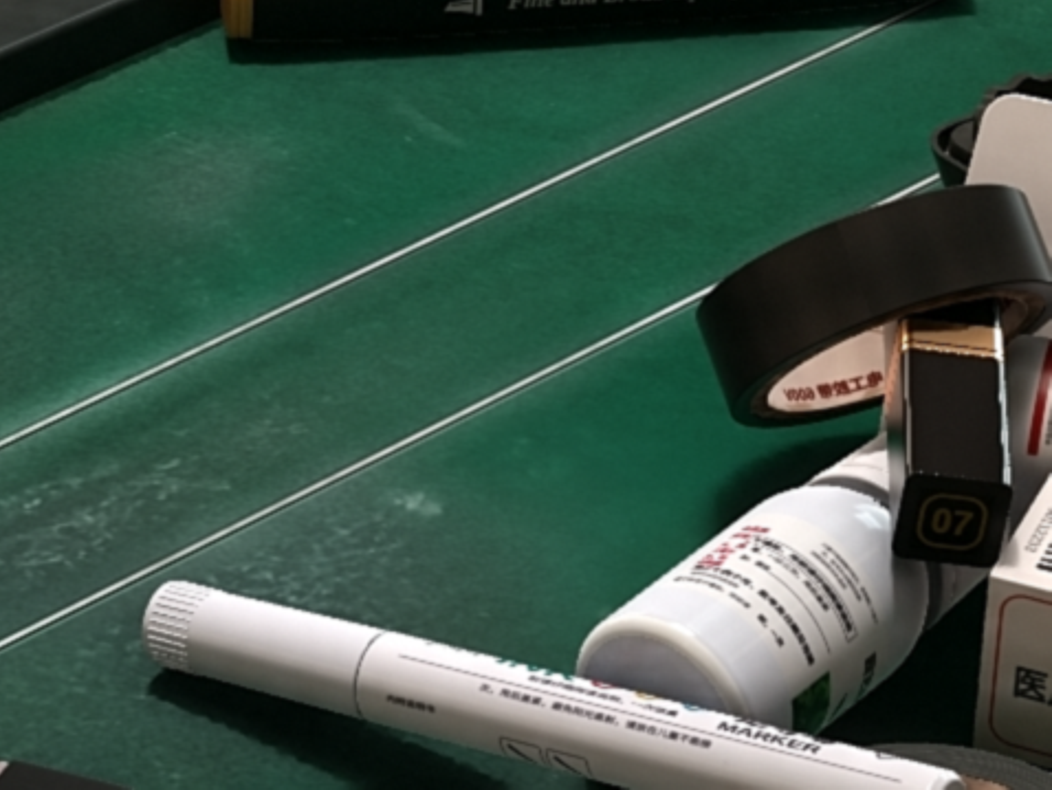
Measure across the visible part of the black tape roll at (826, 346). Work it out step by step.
Physical span ≈ 5.9 cm
Edge pixels: (713, 369), (1043, 240)
Span in the image = √((1043 - 713)² + (369 - 240)²) = 354 px
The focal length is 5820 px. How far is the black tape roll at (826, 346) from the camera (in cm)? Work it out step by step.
Depth = focal length × physical span / span in the image = 5820 × 5.9 / 354 = 97.0 cm
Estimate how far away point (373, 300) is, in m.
1.053
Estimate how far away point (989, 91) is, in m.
1.060
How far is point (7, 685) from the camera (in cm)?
95.2
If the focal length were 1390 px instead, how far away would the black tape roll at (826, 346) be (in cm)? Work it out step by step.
Depth = focal length × physical span / span in the image = 1390 × 5.9 / 354 = 23.2 cm
